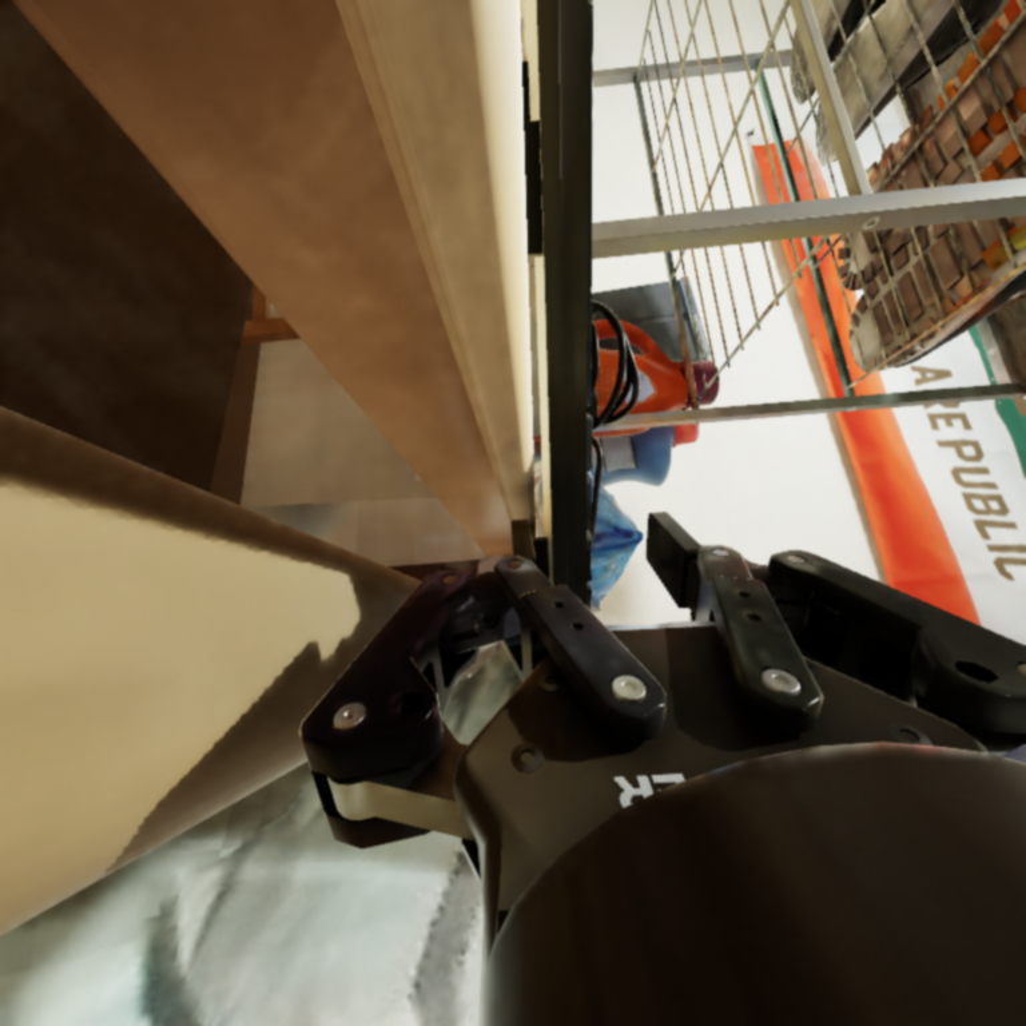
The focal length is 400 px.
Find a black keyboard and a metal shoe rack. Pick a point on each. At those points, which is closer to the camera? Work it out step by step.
Black keyboard: at (547, 112), depth ≈ 10.9 cm
Metal shoe rack: at (782, 221), depth ≈ 24.9 cm
Depths: 10.9 < 24.9
Closer to the camera: black keyboard
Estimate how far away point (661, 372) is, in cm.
59.8
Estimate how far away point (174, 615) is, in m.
0.077
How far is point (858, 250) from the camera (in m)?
0.514
